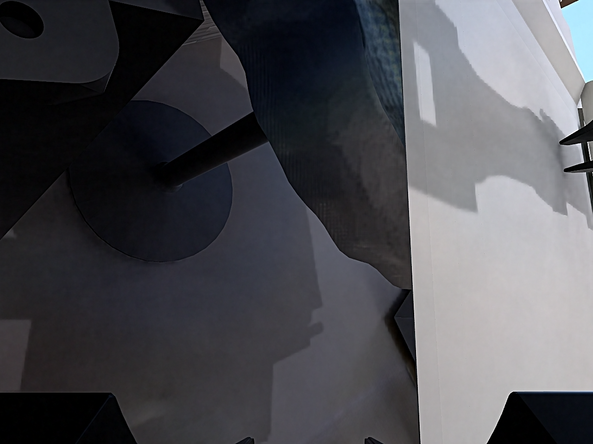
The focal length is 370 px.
- the point at <27, 90> distance from lens: 6.1 centimeters.
- the point at <298, 214> z-depth: 121.6 centimeters.
- depth gap the point at <588, 159> vs the point at <4, 121>: 32.0 centimeters.
- point-to-point distance the point at <200, 140>–the point at <27, 90>: 96.5 centimeters.
- direct distance the point at <4, 121>–the point at <588, 159>: 57.2 centimeters.
- the point at <237, 183> distance from the point at <211, 311>: 36.2 centimeters.
